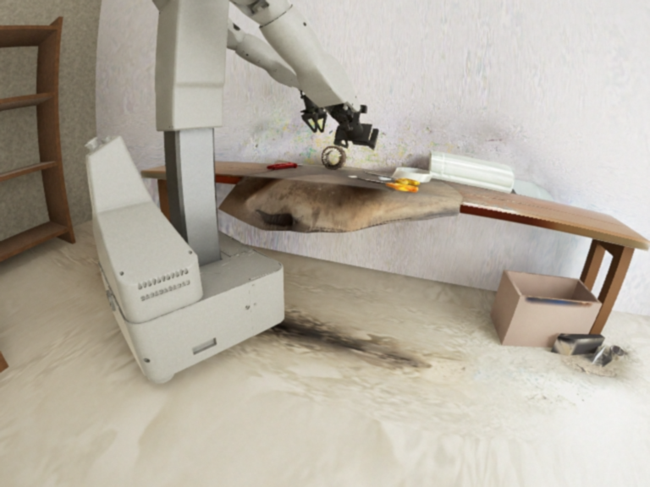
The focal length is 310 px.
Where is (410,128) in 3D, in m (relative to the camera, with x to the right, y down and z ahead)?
(0.353, -0.476, 1.214)

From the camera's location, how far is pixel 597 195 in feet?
3.26

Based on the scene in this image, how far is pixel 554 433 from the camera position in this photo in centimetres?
58.0

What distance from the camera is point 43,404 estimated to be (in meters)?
0.56

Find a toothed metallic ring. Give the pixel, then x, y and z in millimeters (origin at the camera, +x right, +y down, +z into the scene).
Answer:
[333, 166], at (33, -319, 1267)

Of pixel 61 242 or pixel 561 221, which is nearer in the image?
pixel 561 221

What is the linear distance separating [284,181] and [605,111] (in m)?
1.37

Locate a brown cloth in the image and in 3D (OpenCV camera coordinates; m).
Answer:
(300, 191), at (-0.081, -0.168, 1.004)

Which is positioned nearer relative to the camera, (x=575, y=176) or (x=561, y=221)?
(x=561, y=221)

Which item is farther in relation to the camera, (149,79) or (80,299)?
(149,79)

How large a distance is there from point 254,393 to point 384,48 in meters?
1.34

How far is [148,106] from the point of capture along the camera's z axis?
1641 millimetres

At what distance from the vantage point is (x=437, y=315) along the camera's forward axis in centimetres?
113.7

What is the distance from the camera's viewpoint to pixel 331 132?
133.6 centimetres

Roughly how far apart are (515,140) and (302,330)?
1.11 metres

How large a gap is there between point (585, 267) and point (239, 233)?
1.73 metres

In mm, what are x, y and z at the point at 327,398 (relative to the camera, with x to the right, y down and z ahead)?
(8, 412, 766)

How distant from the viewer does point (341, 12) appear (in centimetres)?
111.6

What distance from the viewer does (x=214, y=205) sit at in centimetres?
90.0

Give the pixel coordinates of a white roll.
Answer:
(491, 175)

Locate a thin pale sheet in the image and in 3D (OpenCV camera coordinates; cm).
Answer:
(542, 193), at (89.9, -20.9, 107.7)
